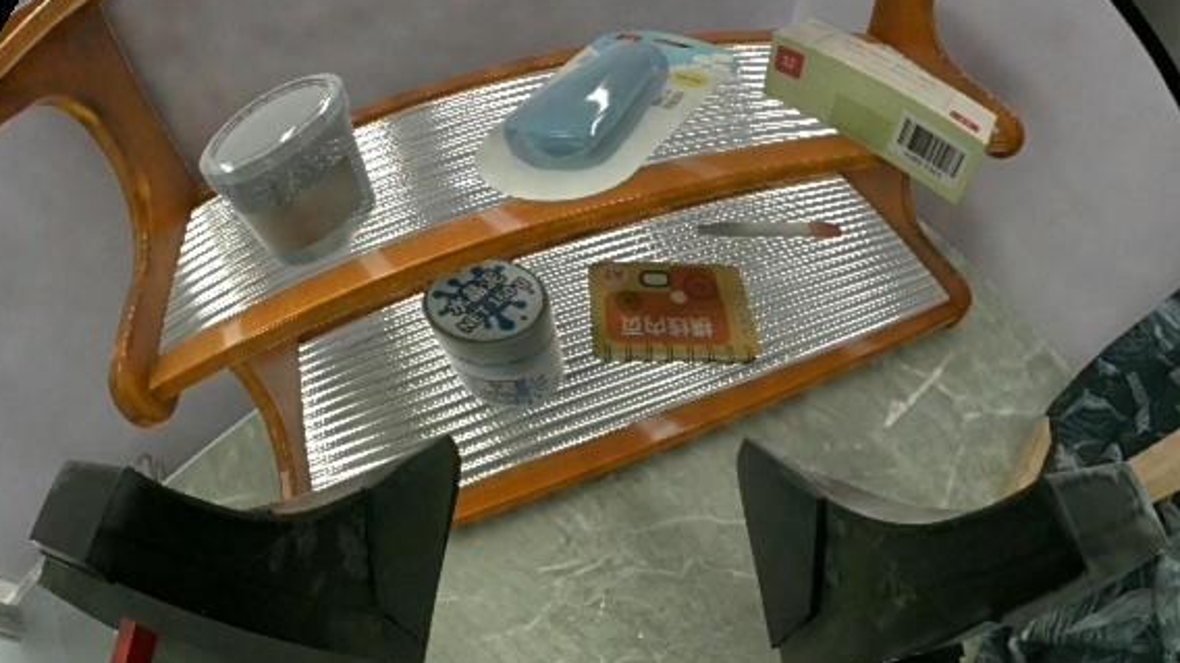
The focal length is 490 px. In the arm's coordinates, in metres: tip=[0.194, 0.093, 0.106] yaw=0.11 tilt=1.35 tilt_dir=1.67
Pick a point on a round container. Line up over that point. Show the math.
Round container: pixel (320, 223)
Spot straight below the gripper: (605, 529)
Offset right in the image ≈ -0.096 m
Offset up in the image ≈ 0.060 m
Image right, in the arm's axes = (cos(yaw), sin(yaw)) = (cos(0.11), sin(0.11)) = (0.994, 0.110)
Image up, in the arm's axes = (-sin(yaw), cos(yaw)) = (-0.110, 0.994)
Move = offset right · image right + offset up · image up = -0.096 · (0.994, 0.110) + 0.060 · (-0.110, 0.994) = (-0.102, 0.049) m
Goal = tip + move = (0.194, 0.093) + (-0.102, 0.049) = (0.092, 0.142) m
Length of the move = √((-0.102)² + 0.049²) = 0.113 m
Already lined up (within 0.02 m)? 0.113 ≥ 0.02, so no
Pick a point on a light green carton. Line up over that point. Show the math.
Light green carton: pixel (875, 84)
Spot straight below the gripper: (605, 529)
Offset right in the image ≈ 0.116 m
Offset up in the image ≈ 0.134 m
Image right, in the arm's axes = (cos(yaw), sin(yaw)) = (cos(0.11), sin(0.11)) = (0.994, 0.110)
Image up, in the arm's axes = (-sin(yaw), cos(yaw)) = (-0.110, 0.994)
Move = offset right · image right + offset up · image up = 0.116 · (0.994, 0.110) + 0.134 · (-0.110, 0.994) = (0.101, 0.146) m
Goal = tip + move = (0.194, 0.093) + (0.101, 0.146) = (0.295, 0.239) m
Length of the move = √(0.101² + 0.146²) = 0.178 m
Already lined up (within 0.02 m)? 0.178 ≥ 0.02, so no
